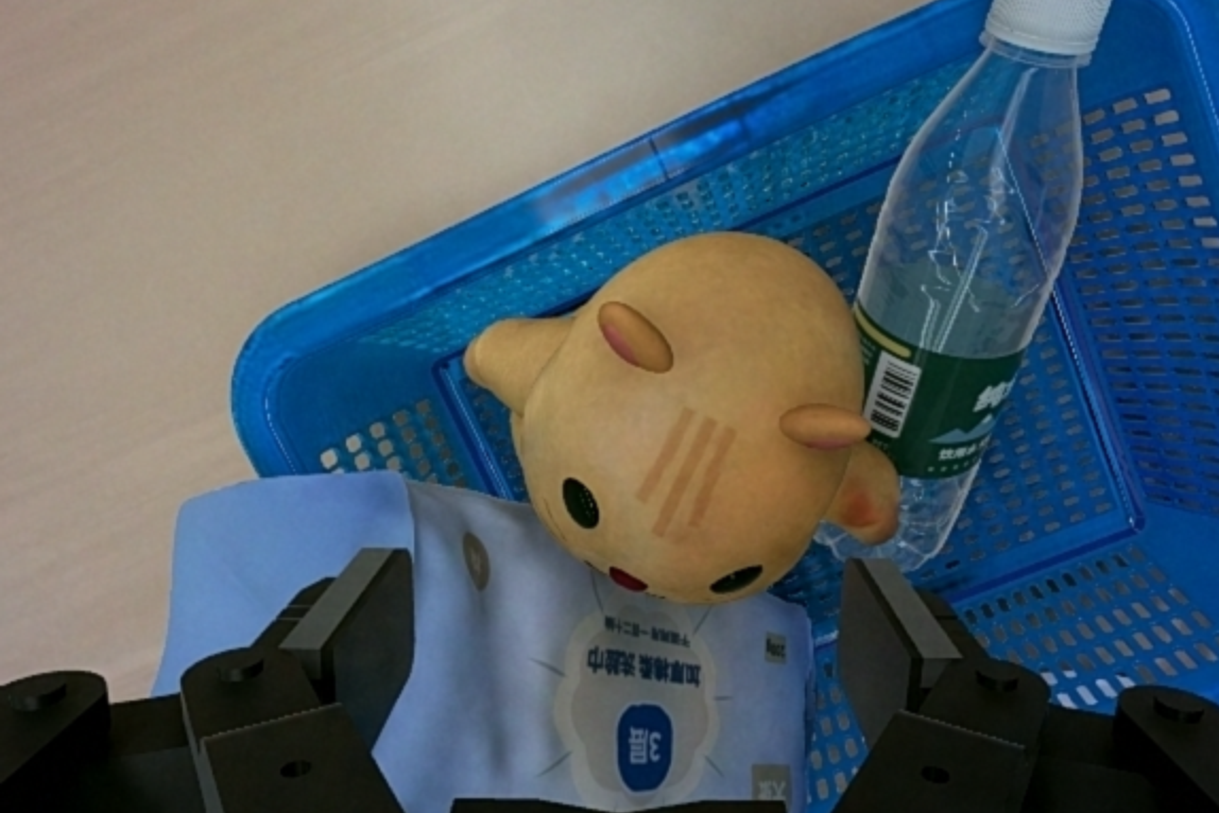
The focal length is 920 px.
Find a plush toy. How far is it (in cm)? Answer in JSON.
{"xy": [657, 455], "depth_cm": 21.5}
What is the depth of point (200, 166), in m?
0.404
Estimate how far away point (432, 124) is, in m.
0.397
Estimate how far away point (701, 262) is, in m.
0.230
